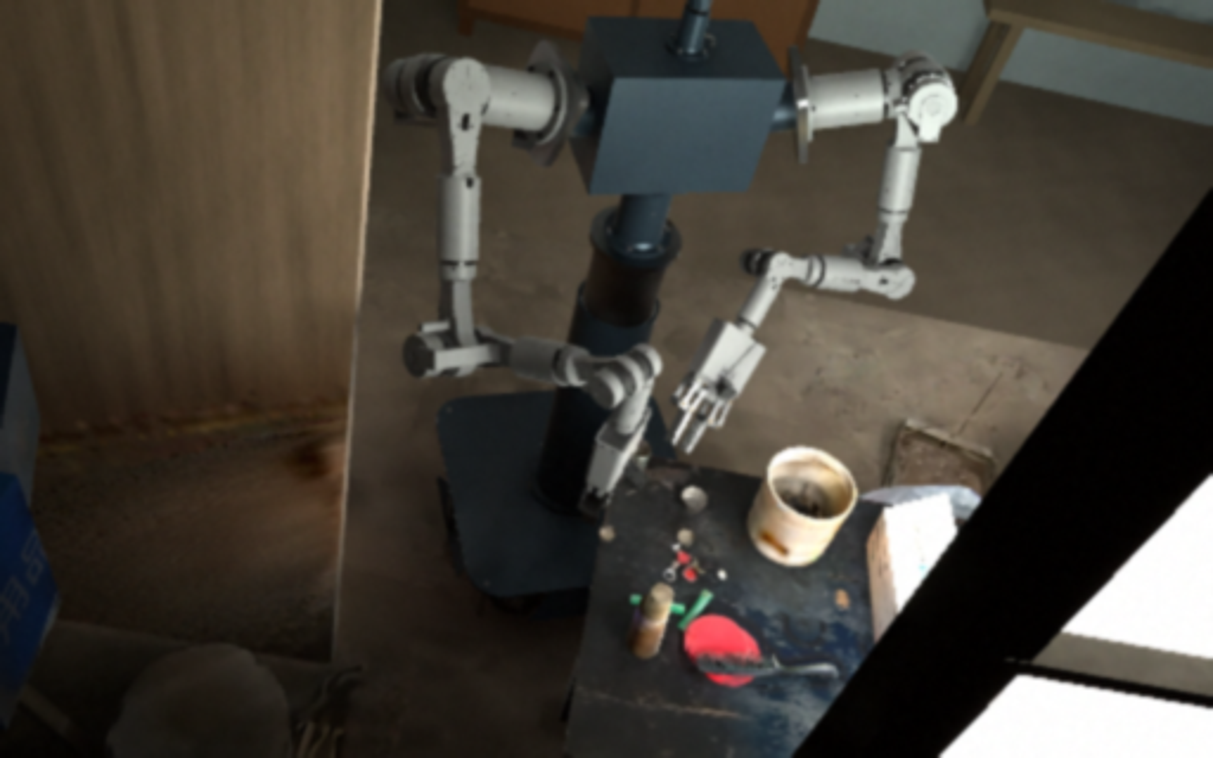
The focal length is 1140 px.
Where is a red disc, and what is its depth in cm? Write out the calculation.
Pixel: (711, 631)
Opposite edges: (685, 640), (748, 640)
Apparent size = 748 - 685 = 63 px
True size ≈ 9.5 cm
Distance = focal length × true size / apparent size = 1140 × 9.5 / 63 = 171.9 cm
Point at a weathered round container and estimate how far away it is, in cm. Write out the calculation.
Pixel: (823, 489)
Opposite edges: (772, 561), (826, 453)
Apparent size = √((826 - 772)² + (561 - 453)²) = 121 px
True size ≈ 19.0 cm
Distance = focal length × true size / apparent size = 1140 × 19.0 / 121 = 179.0 cm
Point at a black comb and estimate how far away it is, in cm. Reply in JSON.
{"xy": [823, 669], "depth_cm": 169.2}
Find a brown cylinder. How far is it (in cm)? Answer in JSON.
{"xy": [650, 636], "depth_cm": 161.4}
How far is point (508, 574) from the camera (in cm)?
232.6
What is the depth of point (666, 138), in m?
1.732
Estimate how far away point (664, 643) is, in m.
1.679
